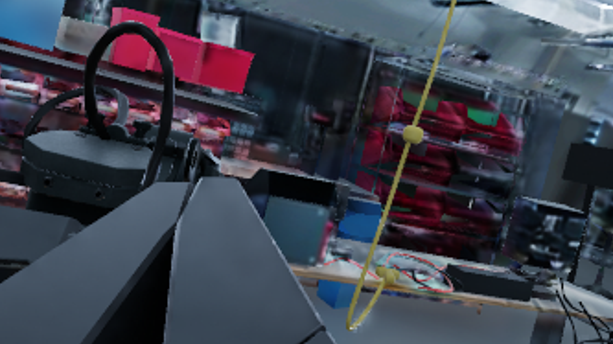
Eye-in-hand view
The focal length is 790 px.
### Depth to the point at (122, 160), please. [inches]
13.9 in

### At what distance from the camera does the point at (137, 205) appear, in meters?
0.075 m

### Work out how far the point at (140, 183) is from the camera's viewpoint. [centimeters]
34.8 cm

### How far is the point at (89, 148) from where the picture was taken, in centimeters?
36.2 cm

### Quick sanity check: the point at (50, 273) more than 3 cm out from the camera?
yes

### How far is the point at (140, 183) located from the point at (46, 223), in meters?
0.058 m

